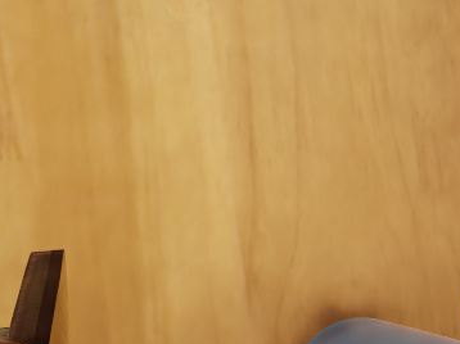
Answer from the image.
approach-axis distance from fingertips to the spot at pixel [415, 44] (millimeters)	134
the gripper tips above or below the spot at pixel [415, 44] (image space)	below
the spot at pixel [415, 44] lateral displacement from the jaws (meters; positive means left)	-0.089
